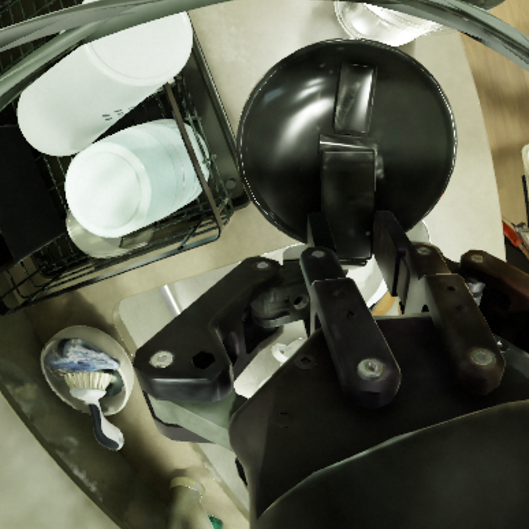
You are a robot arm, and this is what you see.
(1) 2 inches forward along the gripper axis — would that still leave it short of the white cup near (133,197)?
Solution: yes
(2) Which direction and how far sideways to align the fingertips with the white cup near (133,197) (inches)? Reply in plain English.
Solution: With respect to the gripper tips, the lateral displacement of the white cup near (133,197) is 5.0 inches left.
